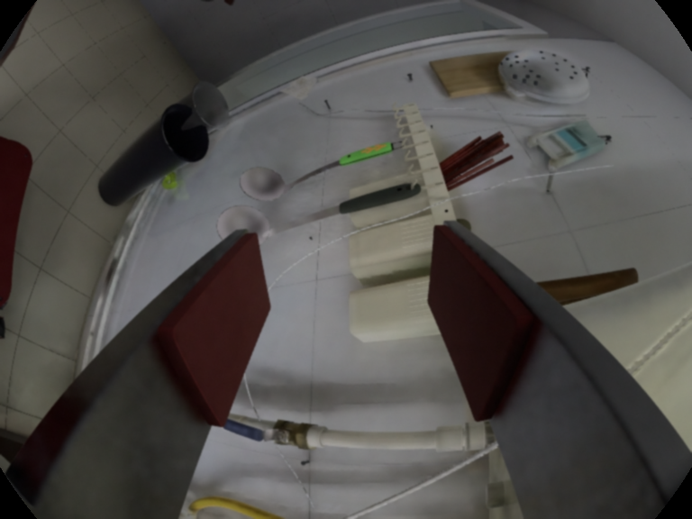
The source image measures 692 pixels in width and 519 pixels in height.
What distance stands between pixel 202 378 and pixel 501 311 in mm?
46

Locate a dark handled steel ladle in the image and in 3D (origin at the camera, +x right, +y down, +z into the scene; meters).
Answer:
(368, 201), at (0.033, -0.086, 0.407)

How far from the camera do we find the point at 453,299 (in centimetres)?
5.5

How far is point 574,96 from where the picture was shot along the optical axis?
16.66 inches

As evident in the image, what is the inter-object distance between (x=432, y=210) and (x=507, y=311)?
35.5cm

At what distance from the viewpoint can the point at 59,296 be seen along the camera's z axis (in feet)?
2.375

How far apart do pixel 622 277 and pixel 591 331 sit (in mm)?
227

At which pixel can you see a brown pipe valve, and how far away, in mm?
(297, 438), 279 mm

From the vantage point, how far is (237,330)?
0.175 feet

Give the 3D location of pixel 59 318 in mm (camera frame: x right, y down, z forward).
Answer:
(-1213, 250, 705)

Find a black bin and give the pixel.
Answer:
(114, 185)

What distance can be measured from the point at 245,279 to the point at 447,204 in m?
0.352

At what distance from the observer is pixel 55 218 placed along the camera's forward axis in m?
0.737

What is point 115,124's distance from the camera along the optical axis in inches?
41.48

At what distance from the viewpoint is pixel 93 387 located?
0.76 inches

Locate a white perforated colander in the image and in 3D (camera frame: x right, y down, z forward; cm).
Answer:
(523,75), at (43.2, -45.0, 47.6)

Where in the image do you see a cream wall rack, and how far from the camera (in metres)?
[439, 190], 0.378 metres

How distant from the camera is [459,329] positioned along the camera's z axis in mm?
51

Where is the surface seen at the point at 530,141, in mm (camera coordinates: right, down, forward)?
(369, -237, 437)

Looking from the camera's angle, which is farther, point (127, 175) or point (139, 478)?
point (127, 175)

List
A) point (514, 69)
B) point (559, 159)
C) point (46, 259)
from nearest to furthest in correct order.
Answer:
point (559, 159) → point (514, 69) → point (46, 259)

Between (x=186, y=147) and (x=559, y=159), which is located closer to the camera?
(x=559, y=159)
